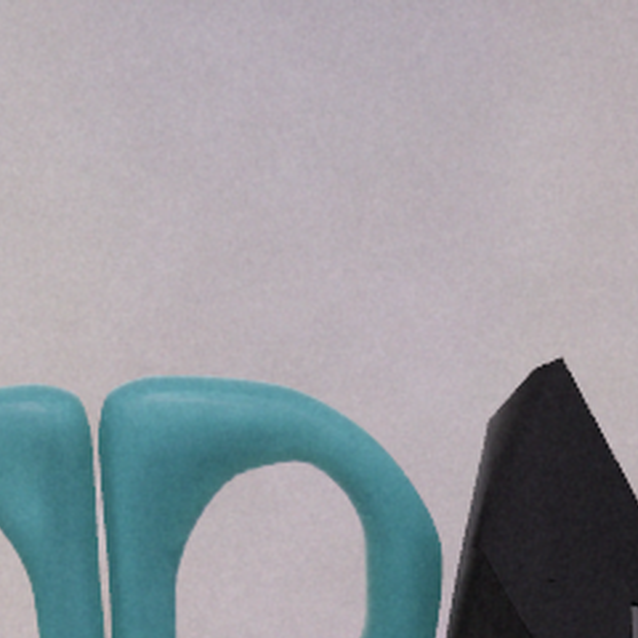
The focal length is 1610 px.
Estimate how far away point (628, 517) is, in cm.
11.3
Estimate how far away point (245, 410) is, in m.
0.13
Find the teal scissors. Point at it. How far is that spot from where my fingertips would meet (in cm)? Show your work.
Where the fingertips would meet: at (99, 441), depth ≈ 13.2 cm
Teal scissors: at (155, 461), depth ≈ 12.9 cm
Ahead = object depth - fingertip depth = 12.9 - 13.2 = -0.3 cm
Right of the fingertips ≈ 0.5 cm
Down from the fingertips ≈ 0.1 cm
Total distance = √(ahead² + right² + down²) = √((-0.3)² + 0.5² + 0.1²) = 0.6 cm
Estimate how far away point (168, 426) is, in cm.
12.9
